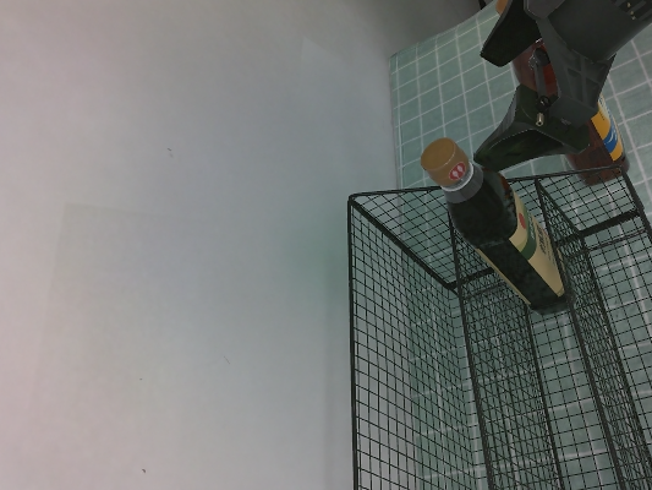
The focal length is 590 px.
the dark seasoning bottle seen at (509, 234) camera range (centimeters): 50
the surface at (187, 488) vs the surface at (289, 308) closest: surface at (187, 488)
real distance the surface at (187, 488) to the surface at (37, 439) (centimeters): 11
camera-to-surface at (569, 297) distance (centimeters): 48
